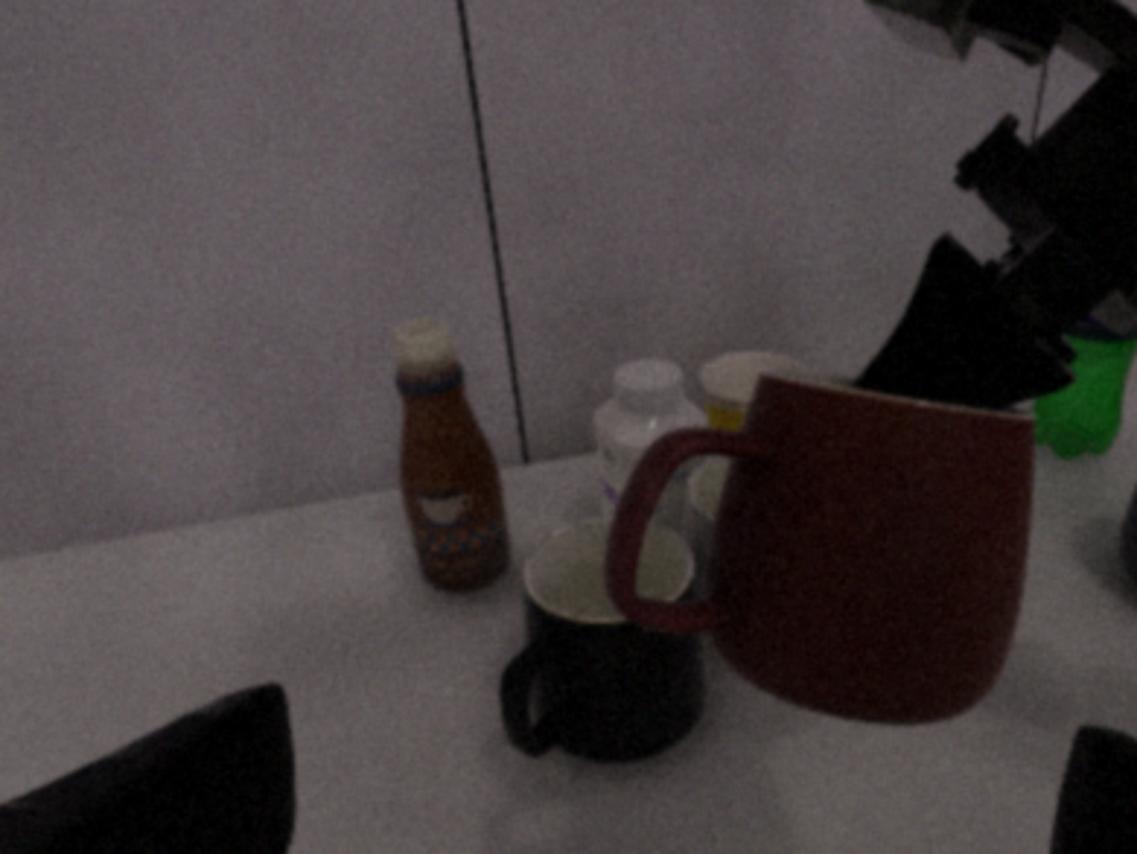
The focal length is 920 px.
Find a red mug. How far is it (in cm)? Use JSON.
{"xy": [922, 587], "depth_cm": 23.2}
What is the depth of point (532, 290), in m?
0.632
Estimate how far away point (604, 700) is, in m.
0.426
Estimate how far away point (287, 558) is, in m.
0.605
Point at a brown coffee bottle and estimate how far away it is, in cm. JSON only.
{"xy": [450, 517], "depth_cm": 53.1}
